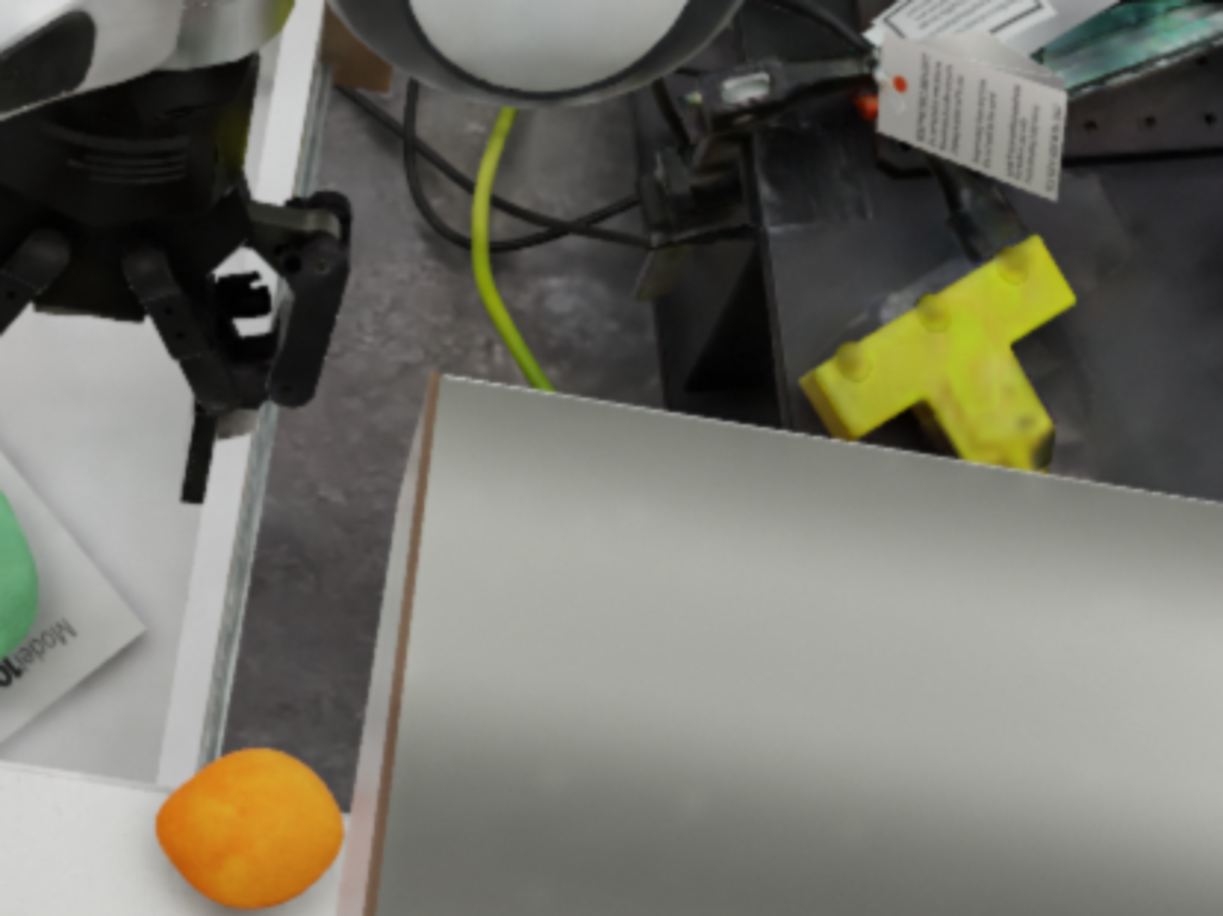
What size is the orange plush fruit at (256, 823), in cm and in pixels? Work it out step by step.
True size ~ 5.3 cm
Opposite edges: (194, 886), (312, 768)
Apparent size = sqrt((312 - 194)**2 + (886 - 768)**2) = 167 px
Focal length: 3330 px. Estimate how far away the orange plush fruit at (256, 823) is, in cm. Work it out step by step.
Distance from the camera = focal length * true size / apparent size = 3330 * 5.3 / 167 = 105.7 cm
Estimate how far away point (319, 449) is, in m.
2.048
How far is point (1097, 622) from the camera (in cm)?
47.5
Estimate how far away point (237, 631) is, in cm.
127.4
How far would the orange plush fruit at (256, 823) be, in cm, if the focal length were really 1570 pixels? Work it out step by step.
Distance from the camera = focal length * true size / apparent size = 1570 * 5.3 / 167 = 49.8 cm
